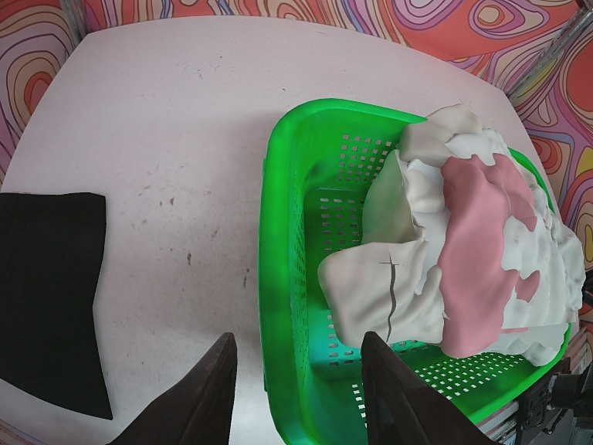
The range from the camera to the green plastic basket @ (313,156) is 22 cm.
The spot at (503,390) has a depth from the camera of 13 cm.
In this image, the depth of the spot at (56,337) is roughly 14 cm.
